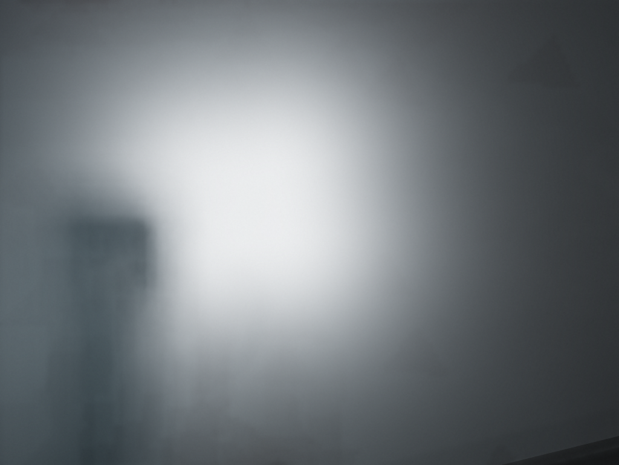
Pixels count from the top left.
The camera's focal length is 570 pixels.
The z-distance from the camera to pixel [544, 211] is 27.0 cm.
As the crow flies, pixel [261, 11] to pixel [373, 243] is 11.0 cm.
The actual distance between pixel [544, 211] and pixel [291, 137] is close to 12.7 cm.
